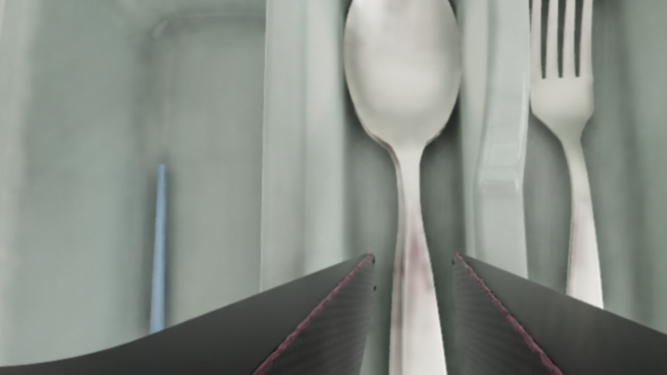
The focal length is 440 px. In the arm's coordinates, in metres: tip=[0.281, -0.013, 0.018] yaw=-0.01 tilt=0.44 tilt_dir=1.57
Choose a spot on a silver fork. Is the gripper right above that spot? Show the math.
Silver fork: at (567, 108)
Spot straight below the gripper: (415, 268)
Gap right in the picture: about 0.057 m
Gap up in the picture: about 0.060 m
Picture right, in the arm's axes = (cos(yaw), sin(yaw)) = (cos(-0.01), sin(-0.01)) = (1.000, -0.010)
Picture up, in the arm's axes = (-sin(yaw), cos(yaw)) = (0.010, 1.000)
Move = gap right * picture right + gap up * picture up = 0.057 * (1.000, -0.010) + 0.060 * (0.010, 1.000) = (0.058, 0.059) m
New position = tip + move = (0.281, -0.013) + (0.058, 0.059) = (0.339, 0.046) m
Length of the move = sqrt(0.058^2 + 0.059^2) = 0.083 m
Lined up (within 0.02 m)? 0.083 >= 0.02, so no
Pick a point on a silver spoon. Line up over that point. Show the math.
Silver spoon: at (416, 31)
Spot straight below the gripper: (415, 268)
Gap right in the picture: about 0.000 m
Gap up in the picture: about 0.090 m
Picture right, in the arm's axes = (cos(yaw), sin(yaw)) = (cos(-0.01), sin(-0.01)) = (1.000, -0.010)
Picture up, in the arm's axes = (-sin(yaw), cos(yaw)) = (0.010, 1.000)
Move = gap right * picture right + gap up * picture up = 0.000 * (1.000, -0.010) + 0.090 * (0.010, 1.000) = (0.001, 0.090) m
New position = tip + move = (0.281, -0.013) + (0.001, 0.090) = (0.282, 0.077) m
Length of the move = sqrt(0.001^2 + 0.090^2) = 0.090 m
Already lined up (within 0.02 m)? 0.090 >= 0.02, so no
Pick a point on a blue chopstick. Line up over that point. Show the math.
Blue chopstick: at (160, 216)
Spot straight below the gripper: (415, 268)
Gap right in the picture: about -0.099 m
Gap up in the picture: about 0.019 m
Picture right, in the arm's axes = (cos(yaw), sin(yaw)) = (cos(-0.01), sin(-0.01)) = (1.000, -0.010)
Picture up, in the arm's axes = (-sin(yaw), cos(yaw)) = (0.010, 1.000)
Move = gap right * picture right + gap up * picture up = -0.099 * (1.000, -0.010) + 0.019 * (0.010, 1.000) = (-0.099, 0.020) m
New position = tip + move = (0.281, -0.013) + (-0.099, 0.020) = (0.182, 0.007) m
Length of the move = sqrt((-0.099)^2 + 0.020^2) = 0.101 m
Already lined up (within 0.02 m)? 0.101 >= 0.02, so no
